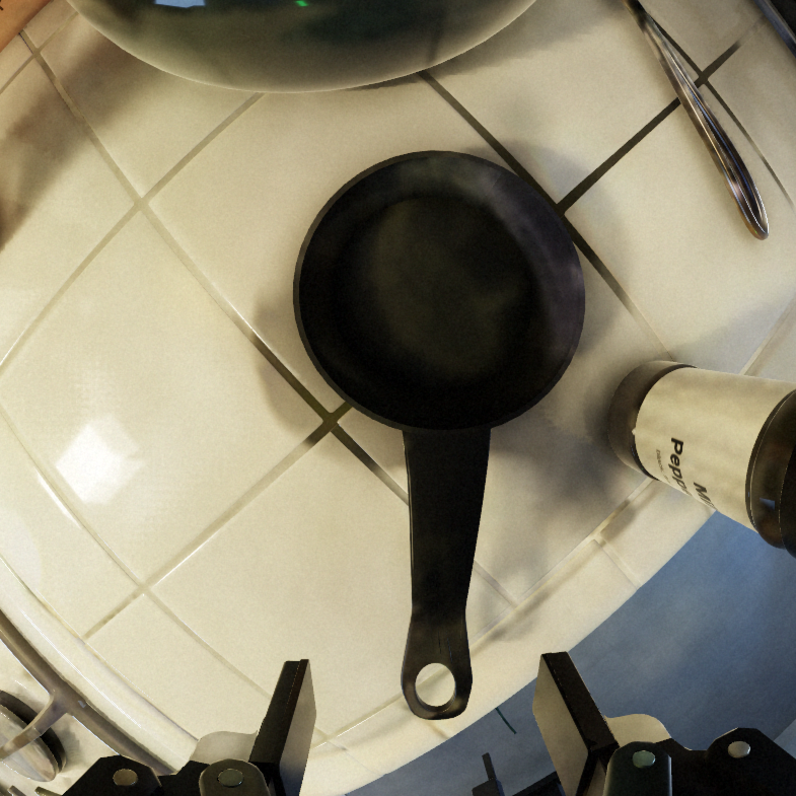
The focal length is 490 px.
Query: how much distance between gripper fingers and the spot at pixel (97, 713)
Round it. Tell me briefly.
Result: roughly 21 cm
Query: fingertips to the spot at pixel (138, 353) under 8 cm? True or false?
Result: false
